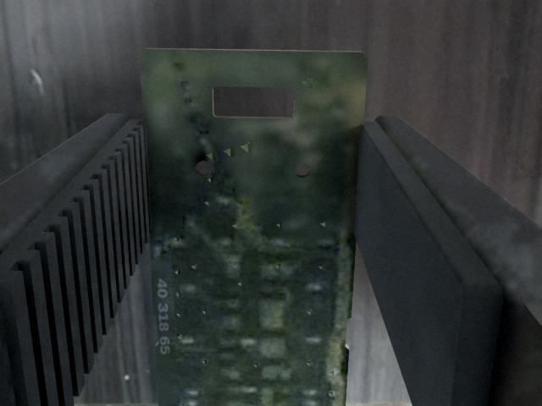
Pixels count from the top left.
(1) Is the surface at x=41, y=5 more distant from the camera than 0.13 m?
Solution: Yes.
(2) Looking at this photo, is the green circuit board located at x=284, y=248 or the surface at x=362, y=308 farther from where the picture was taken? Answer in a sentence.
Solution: Between the surface at x=362, y=308 and the green circuit board located at x=284, y=248, the one that lies farther from the camera is the surface at x=362, y=308.
